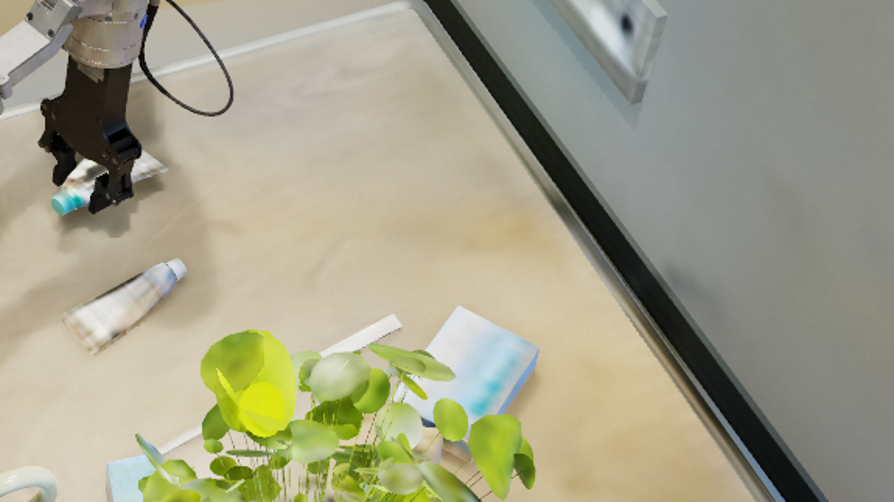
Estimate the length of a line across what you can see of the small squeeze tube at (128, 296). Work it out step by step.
Physical size: about 9.1 cm
Opposite edges: (74, 335), (170, 267)
Size in pixels = sqrt((170 - 74)^2 + (335 - 267)^2) = 118 px
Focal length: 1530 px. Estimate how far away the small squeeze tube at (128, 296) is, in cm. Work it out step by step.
Distance from the camera = focal length * physical size / size in pixels = 1530 * 9.1 / 118 = 118.0 cm
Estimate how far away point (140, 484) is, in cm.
92.5
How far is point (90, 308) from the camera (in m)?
1.203
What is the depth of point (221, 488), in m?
0.889
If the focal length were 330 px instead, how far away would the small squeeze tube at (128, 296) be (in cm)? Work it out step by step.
Distance from the camera = focal length * physical size / size in pixels = 330 * 9.1 / 118 = 25.4 cm
